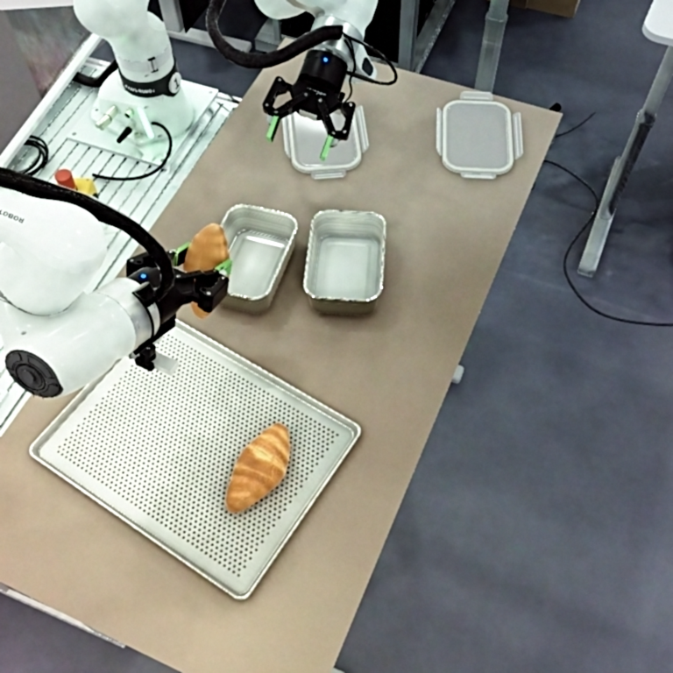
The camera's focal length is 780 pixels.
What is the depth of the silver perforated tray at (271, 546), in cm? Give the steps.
Physical size ≈ 30.8 cm
Edges: (134, 528), (249, 361)
Apparent size = √((249 - 134)² + (528 - 361)²) = 203 px
Distance = focal length × physical size / apparent size = 780 × 30.8 / 203 = 118.3 cm
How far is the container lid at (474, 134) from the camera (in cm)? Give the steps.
Physical size ≈ 16.4 cm
Edges: (436, 134), (522, 134)
Apparent size = 522 - 436 = 86 px
Distance = focal length × physical size / apparent size = 780 × 16.4 / 86 = 148.7 cm
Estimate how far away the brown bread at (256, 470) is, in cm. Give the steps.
Physical size ≈ 13.1 cm
Edges: (225, 502), (289, 438)
Apparent size = √((289 - 225)² + (502 - 438)²) = 91 px
Distance = focal length × physical size / apparent size = 780 × 13.1 / 91 = 112.3 cm
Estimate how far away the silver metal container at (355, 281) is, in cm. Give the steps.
Physical size ≈ 12.8 cm
Edges: (306, 259), (383, 265)
Apparent size = √((383 - 306)² + (265 - 259)²) = 77 px
Distance = focal length × physical size / apparent size = 780 × 12.8 / 77 = 129.7 cm
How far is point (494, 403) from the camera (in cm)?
219.8
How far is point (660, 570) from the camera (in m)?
1.95
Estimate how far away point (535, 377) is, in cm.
224.1
